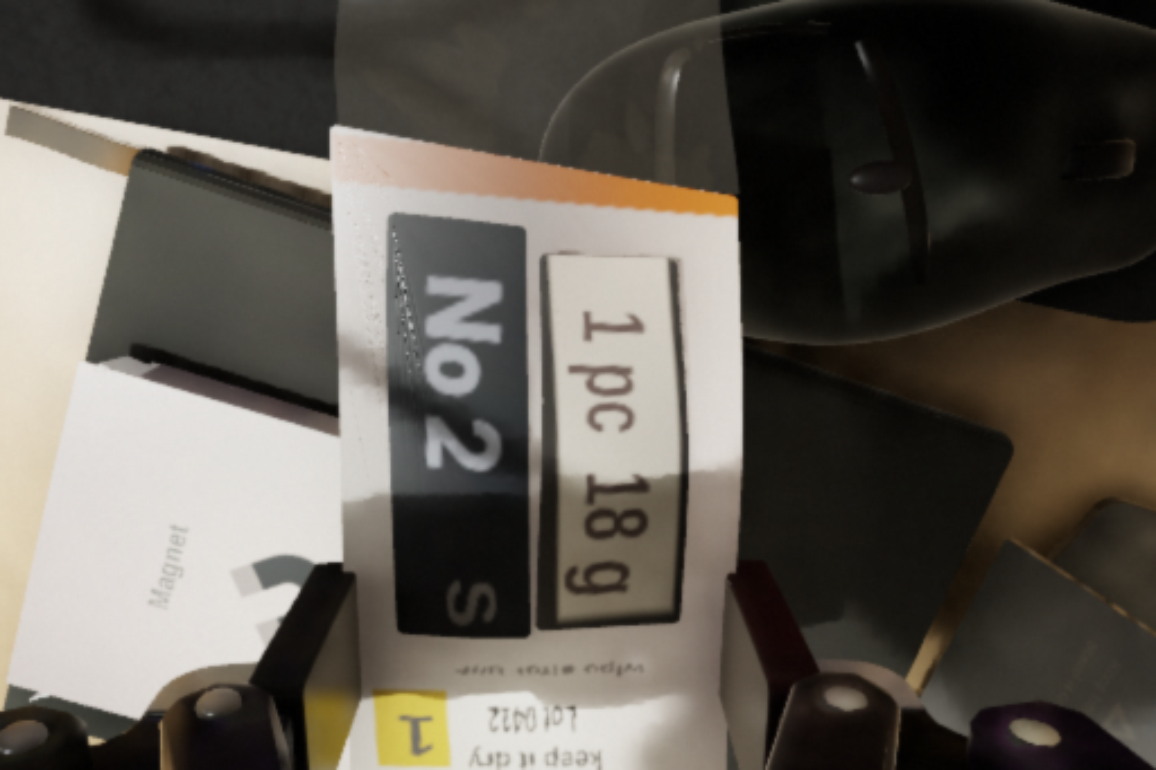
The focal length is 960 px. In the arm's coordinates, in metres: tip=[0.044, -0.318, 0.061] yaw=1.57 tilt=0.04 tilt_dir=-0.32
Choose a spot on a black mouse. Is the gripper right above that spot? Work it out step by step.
Black mouse: pixel (1053, 143)
Spot straight below the gripper: (550, 454)
Error right in the image ~ 0.098 m
Error up in the image ~ 0.072 m
Image right, in the arm's axes = (cos(yaw), sin(yaw)) = (cos(1.57), sin(1.57)) = (0.001, 1.000)
Image up, in the arm's axes = (-sin(yaw), cos(yaw)) = (-1.000, 0.001)
Move = error right * image right + error up * image up = 0.098 * (0.001, 1.000) + 0.072 * (-1.000, 0.001) = (-0.072, 0.098) m
New position = tip + move = (0.044, -0.318) + (-0.072, 0.098) = (-0.028, -0.220) m
Distance to move = sqrt((-0.072)**2 + 0.098**2) = 0.122 m
Lined up (within 0.02 m)? 0.122 >= 0.02, so no
